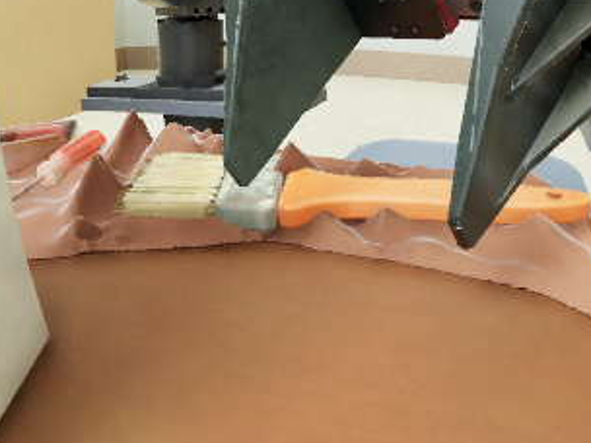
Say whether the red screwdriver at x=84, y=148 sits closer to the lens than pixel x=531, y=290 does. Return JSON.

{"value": false}

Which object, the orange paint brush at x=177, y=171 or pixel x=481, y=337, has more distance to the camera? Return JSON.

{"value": "orange paint brush at x=177, y=171"}

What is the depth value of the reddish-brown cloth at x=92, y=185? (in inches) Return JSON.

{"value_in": 9.7}

